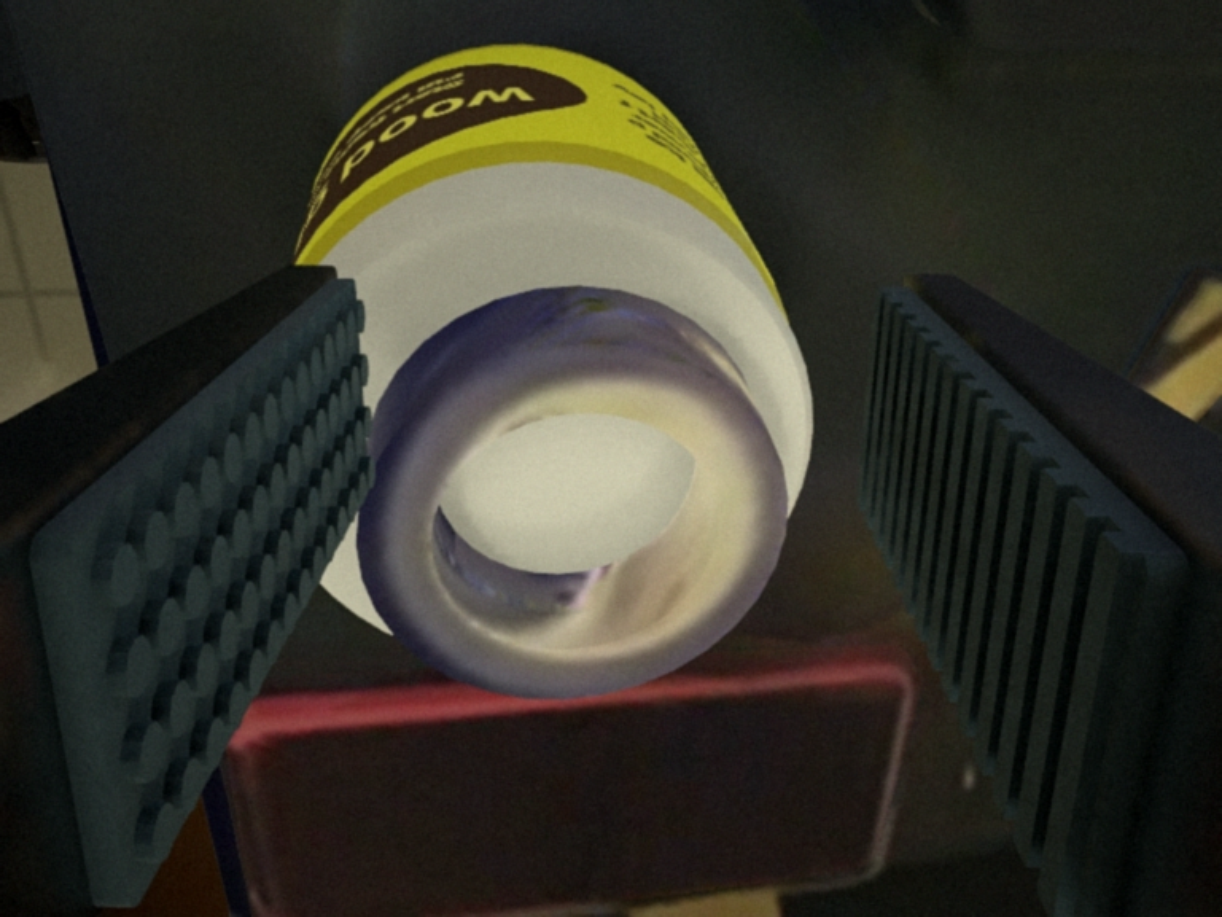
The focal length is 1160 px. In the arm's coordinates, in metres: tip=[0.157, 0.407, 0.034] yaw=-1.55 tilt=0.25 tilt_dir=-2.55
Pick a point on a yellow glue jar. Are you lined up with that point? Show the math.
Yellow glue jar: pixel (538, 88)
Spot straight below the gripper: (584, 255)
Error right in the picture: about -0.003 m
Error up in the picture: about 0.008 m
Picture right, in the arm's axes = (cos(yaw), sin(yaw)) = (cos(-1.55), sin(-1.55)) = (0.021, -1.000)
Picture up, in the arm's axes = (-sin(yaw), cos(yaw)) = (1.000, 0.021)
Move = error right * picture right + error up * picture up = -0.003 * (0.021, -1.000) + 0.008 * (1.000, 0.021) = (0.008, 0.003) m
New position = tip + move = (0.157, 0.407) + (0.008, 0.003) = (0.165, 0.410) m
Length of the move = sqrt(0.008^2 + 0.003^2) = 0.009 m
Lined up (within 0.02 m)? 0.009 < 0.02, so yes
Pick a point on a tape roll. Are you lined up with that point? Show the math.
Tape roll: pixel (465, 626)
Spot straight below the gripper: (584, 255)
Error right in the picture: about -0.018 m
Error up in the picture: about -0.044 m
Picture right, in the arm's axes = (cos(yaw), sin(yaw)) = (cos(-1.55), sin(-1.55)) = (0.021, -1.000)
Picture up, in the arm's axes = (-sin(yaw), cos(yaw)) = (1.000, 0.021)
Move = error right * picture right + error up * picture up = -0.018 * (0.021, -1.000) + (-0.044) * (1.000, 0.021) = (-0.044, 0.017) m
New position = tip + move = (0.157, 0.407) + (-0.044, 0.017) = (0.113, 0.424) m
Length of the move = sqrt((-0.044)^2 + 0.017^2) = 0.047 m
Lined up (within 0.02 m)? 0.047 >= 0.02, so no
